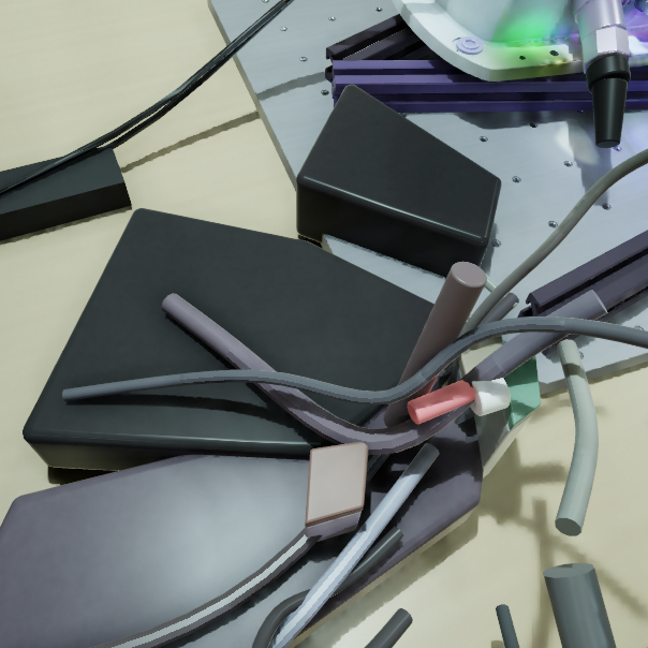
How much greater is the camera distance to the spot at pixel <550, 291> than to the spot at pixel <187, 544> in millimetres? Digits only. 62
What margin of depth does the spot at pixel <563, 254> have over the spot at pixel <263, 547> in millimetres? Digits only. 108
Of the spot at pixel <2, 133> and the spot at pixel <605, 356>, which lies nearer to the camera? spot at pixel <605, 356>
